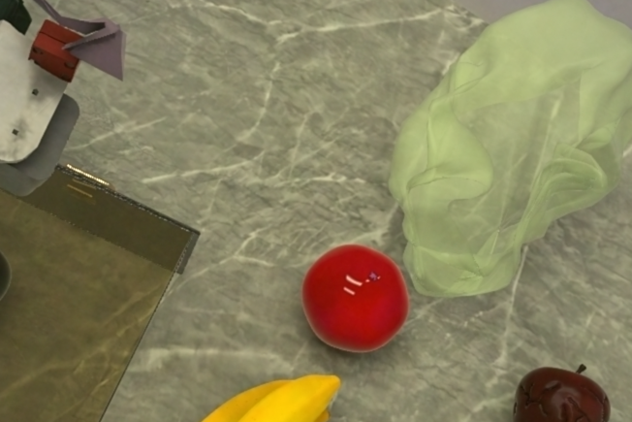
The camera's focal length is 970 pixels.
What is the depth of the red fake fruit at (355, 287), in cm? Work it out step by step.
Real size: about 7.1 cm
Endpoints: (355, 244), (355, 352)
Size in the image = 352 - 244 = 108 px
Depth = focal length * real size / size in the image = 970 * 7.1 / 108 = 63.8 cm
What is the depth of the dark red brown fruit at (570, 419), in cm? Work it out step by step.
Real size: about 6.4 cm
Endpoints: (513, 419), (609, 419)
Size in the image = 609 - 513 = 96 px
Depth = focal length * real size / size in the image = 970 * 6.4 / 96 = 64.7 cm
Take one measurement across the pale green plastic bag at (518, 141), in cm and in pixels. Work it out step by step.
Real size: about 22.7 cm
Endpoints: (404, 261), (627, 27)
Size in the image = sqrt((627 - 404)^2 + (261 - 27)^2) = 323 px
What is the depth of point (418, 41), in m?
0.834
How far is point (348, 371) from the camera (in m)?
0.670
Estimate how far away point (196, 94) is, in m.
0.738
